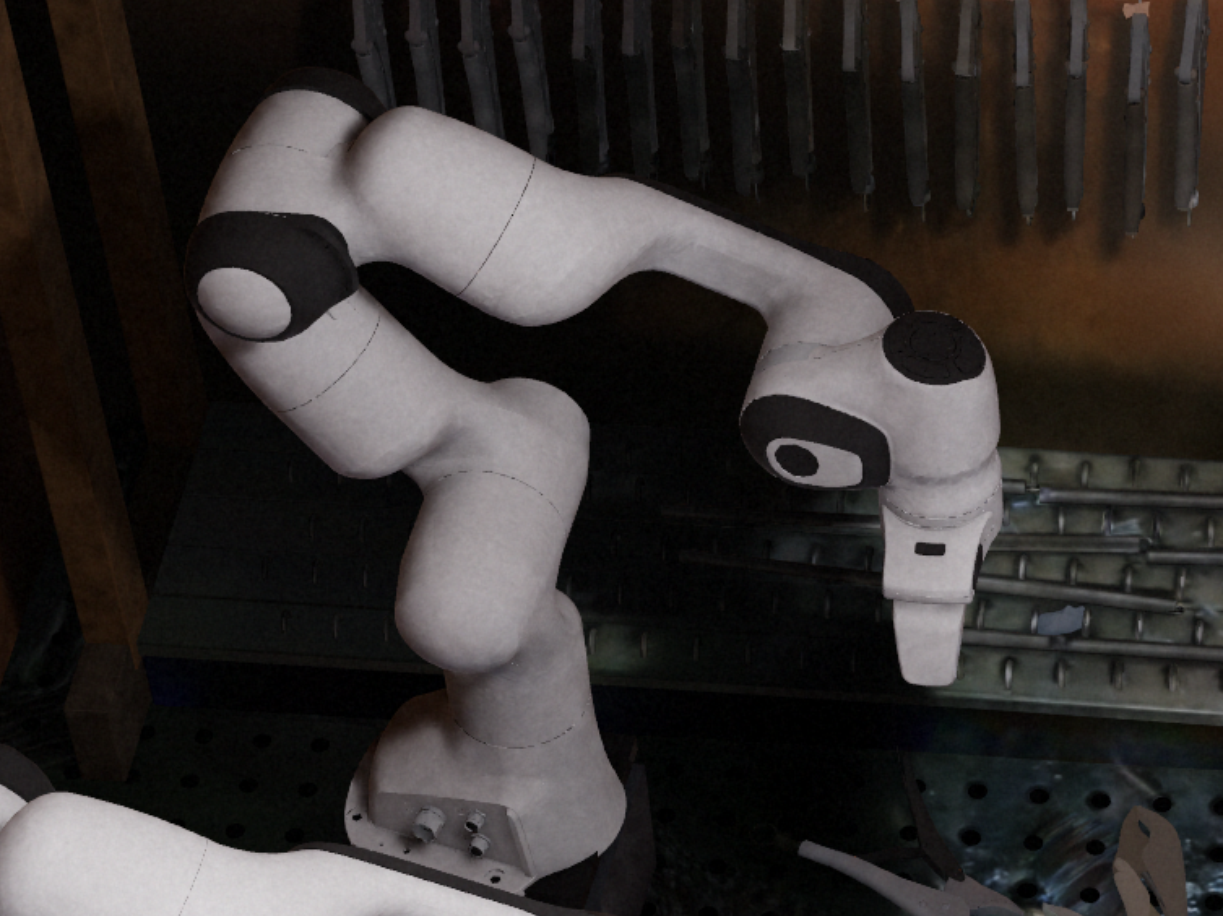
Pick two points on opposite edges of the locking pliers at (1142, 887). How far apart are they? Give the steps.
Physical span ≈ 5.4 cm
Opposite edges: (1119, 891), (1185, 882)
Apparent span = √((1185 − 1119)² + (891 − 882)²) = 67 px
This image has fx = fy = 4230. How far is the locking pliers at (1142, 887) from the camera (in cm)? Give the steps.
Depth = focal length × physical span / apparent span = 4230 × 5.4 / 67 = 340.9 cm
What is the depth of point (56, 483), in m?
3.463
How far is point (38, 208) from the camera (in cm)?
327.9
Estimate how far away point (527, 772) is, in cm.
326.1
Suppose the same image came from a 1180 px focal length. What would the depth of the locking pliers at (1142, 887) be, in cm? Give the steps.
Depth = focal length × physical span / apparent span = 1180 × 5.4 / 67 = 95.1 cm
